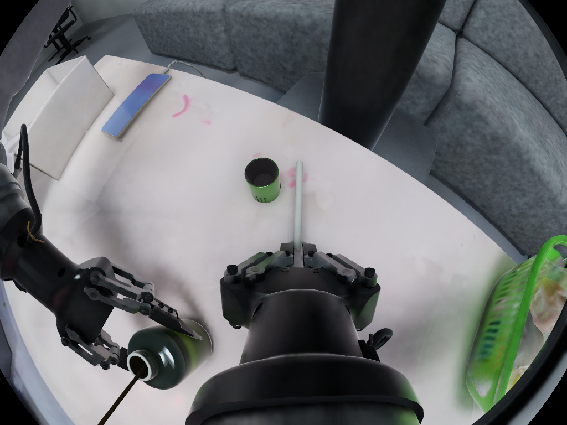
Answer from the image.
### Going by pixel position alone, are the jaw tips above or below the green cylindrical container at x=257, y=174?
below

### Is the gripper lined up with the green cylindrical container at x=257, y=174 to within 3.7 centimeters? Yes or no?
no

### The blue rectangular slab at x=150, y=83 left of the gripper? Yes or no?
yes

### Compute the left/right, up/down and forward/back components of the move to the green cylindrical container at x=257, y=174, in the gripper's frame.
4.5 centimeters left, 7.0 centimeters up, 3.0 centimeters forward

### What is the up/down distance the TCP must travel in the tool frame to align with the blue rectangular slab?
26.6 centimeters up

